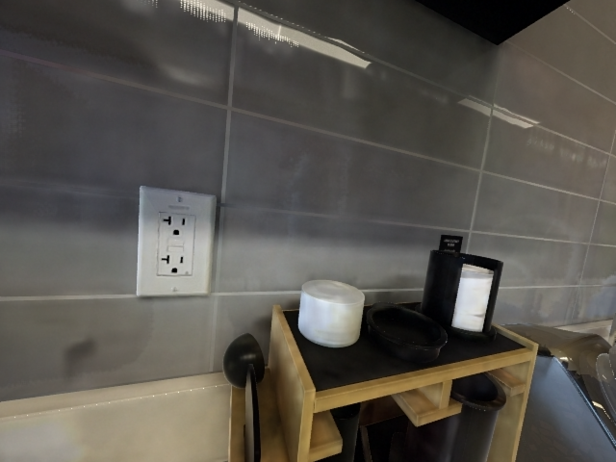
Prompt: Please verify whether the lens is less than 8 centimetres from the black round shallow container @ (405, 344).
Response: No.

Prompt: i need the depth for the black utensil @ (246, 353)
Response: Roughly 19.1 centimetres.

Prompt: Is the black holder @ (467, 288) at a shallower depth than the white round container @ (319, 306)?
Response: No.

